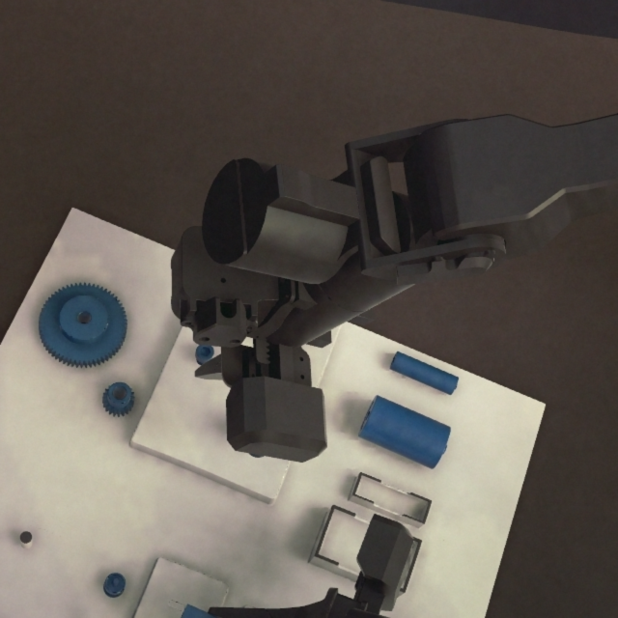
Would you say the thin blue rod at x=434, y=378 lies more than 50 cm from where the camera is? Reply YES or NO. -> YES
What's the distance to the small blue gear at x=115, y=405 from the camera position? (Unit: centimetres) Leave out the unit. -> 83.7
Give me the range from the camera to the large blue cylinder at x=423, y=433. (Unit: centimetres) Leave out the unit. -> 85.3
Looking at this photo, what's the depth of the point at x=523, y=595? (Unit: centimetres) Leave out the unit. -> 86.2
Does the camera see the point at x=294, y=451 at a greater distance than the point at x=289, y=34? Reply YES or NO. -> NO
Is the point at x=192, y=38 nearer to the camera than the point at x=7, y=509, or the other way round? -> point at x=7, y=509
